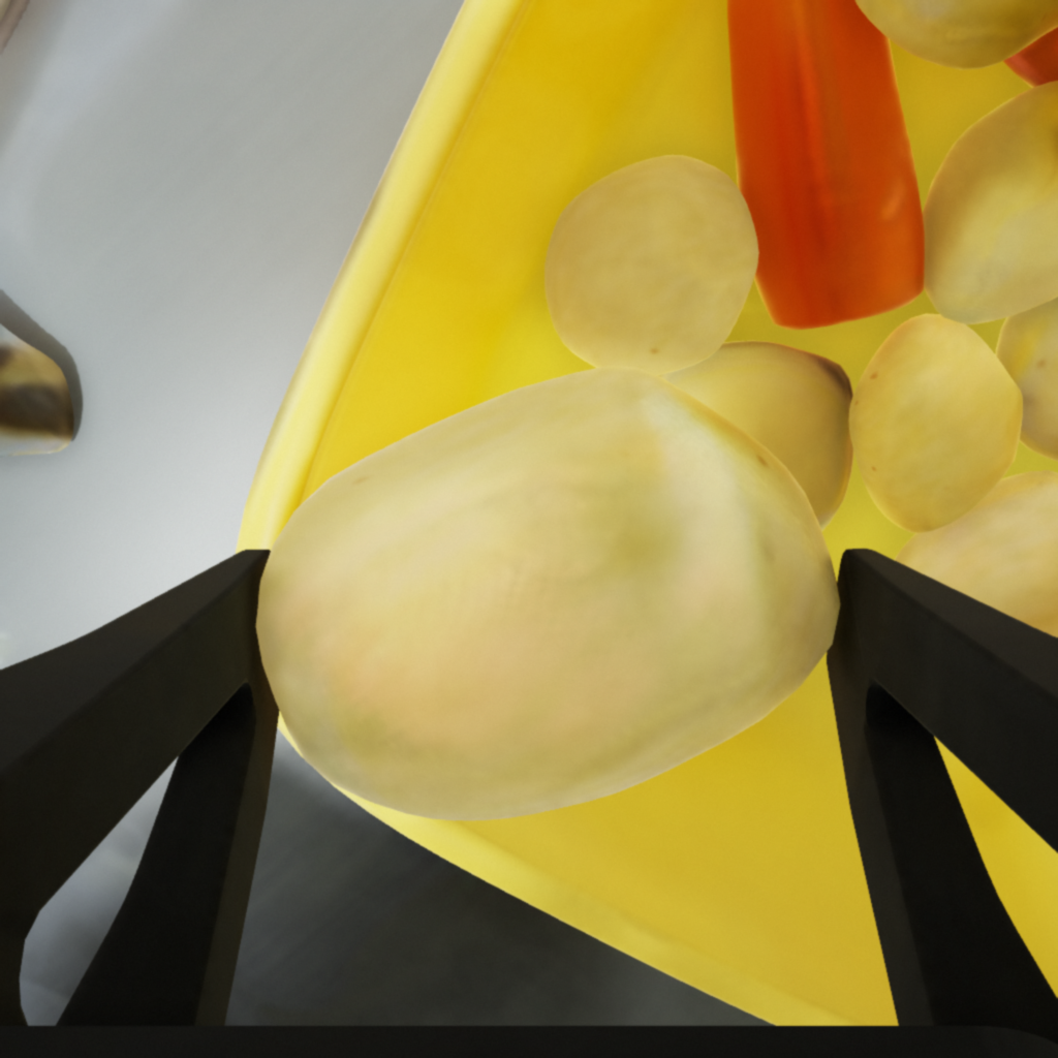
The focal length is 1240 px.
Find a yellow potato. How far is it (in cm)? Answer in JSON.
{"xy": [444, 619], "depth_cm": 10.3}
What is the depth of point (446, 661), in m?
0.103
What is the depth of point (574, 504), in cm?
10.3
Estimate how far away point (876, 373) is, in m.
0.234
